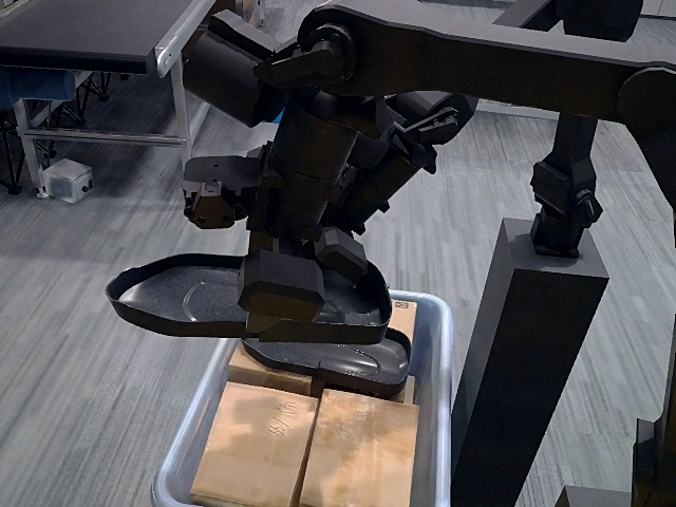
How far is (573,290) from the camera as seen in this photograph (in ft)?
3.018

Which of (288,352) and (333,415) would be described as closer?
(333,415)

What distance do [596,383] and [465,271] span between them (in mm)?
609

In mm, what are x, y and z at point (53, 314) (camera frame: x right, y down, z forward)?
(-911, 194, 1948)

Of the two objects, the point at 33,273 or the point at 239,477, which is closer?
the point at 239,477

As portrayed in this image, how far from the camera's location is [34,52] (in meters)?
1.876

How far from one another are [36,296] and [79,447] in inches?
26.05

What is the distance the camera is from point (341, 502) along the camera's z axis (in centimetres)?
89.7

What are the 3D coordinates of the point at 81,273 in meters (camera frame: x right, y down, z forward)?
(-0.892, 0.068, 2.120)

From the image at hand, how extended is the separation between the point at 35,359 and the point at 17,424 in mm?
233

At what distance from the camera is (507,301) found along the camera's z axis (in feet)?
3.095

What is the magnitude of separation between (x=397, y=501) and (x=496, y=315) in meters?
0.327

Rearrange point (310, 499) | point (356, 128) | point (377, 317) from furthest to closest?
point (310, 499), point (377, 317), point (356, 128)

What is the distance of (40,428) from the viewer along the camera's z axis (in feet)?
5.257

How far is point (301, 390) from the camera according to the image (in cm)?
109.5

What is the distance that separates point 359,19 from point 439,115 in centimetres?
29.7

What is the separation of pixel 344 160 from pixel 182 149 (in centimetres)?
200.8

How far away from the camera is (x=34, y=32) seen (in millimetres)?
2004

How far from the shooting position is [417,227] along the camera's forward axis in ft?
8.113

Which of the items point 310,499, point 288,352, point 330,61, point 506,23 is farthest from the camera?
point 288,352

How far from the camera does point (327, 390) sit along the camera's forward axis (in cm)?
106.4

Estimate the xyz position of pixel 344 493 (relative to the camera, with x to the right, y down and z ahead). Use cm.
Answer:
(1.0, 35.9, 90.9)
